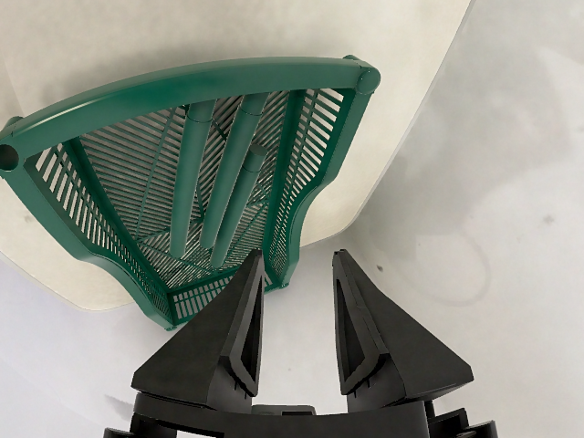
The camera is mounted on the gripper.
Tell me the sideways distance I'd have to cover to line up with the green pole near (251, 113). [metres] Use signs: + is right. -0.034
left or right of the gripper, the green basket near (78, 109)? left
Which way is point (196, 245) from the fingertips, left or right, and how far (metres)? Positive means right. -0.133
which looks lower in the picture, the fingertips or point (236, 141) the fingertips
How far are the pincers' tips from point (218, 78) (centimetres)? 9.6
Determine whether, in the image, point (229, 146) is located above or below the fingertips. above
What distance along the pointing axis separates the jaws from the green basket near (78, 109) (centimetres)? 1.2
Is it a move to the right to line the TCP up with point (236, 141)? no
